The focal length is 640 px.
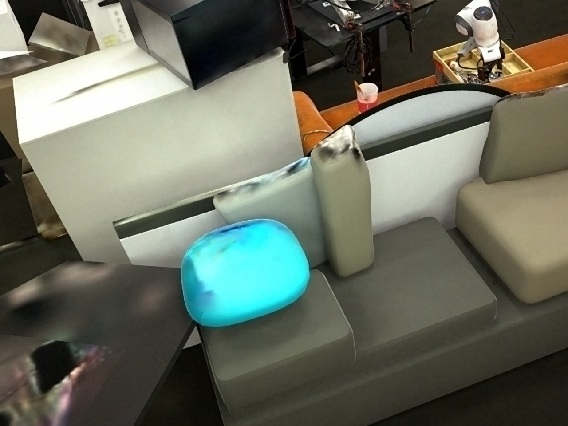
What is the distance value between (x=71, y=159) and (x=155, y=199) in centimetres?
34.5

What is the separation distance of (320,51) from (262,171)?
204.7 cm

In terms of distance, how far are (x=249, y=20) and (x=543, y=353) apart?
1.534 m

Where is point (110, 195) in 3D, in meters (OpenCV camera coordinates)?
(-0.613, -0.063, 2.272)

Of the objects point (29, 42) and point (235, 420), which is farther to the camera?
point (29, 42)

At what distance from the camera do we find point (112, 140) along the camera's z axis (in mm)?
2144

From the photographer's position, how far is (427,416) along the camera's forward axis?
7.528 feet

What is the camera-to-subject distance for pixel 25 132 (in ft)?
6.804

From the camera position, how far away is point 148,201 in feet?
7.703

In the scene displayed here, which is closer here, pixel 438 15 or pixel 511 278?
pixel 511 278

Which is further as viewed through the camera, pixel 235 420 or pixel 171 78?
pixel 171 78

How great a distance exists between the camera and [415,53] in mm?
4053

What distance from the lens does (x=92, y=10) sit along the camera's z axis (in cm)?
279.7

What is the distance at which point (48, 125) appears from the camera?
2.084 metres

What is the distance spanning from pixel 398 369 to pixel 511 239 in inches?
21.79

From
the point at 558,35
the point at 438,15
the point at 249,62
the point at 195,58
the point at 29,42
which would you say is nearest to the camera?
the point at 195,58

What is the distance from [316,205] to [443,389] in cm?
79.6

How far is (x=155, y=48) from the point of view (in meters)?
2.191

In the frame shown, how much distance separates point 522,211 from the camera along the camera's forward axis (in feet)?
7.012

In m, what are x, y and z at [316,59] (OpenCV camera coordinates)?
(0.212, -0.996, 4.185)

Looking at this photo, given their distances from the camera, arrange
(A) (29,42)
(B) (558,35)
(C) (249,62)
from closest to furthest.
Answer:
(C) (249,62)
(A) (29,42)
(B) (558,35)

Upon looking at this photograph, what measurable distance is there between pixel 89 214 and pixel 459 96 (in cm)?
133.5

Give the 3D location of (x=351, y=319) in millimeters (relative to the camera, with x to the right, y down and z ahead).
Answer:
(216, 341, 2059)
